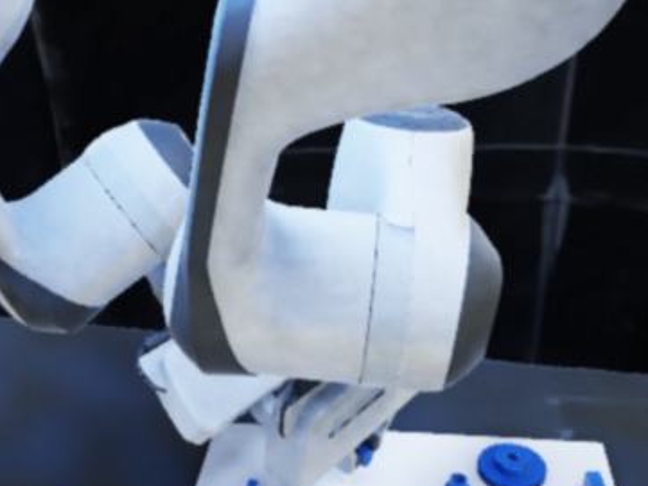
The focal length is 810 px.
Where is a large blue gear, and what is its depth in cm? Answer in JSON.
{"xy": [514, 468], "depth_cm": 73.6}
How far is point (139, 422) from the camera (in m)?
0.860
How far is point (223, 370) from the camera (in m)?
0.442
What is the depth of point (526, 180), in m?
1.284
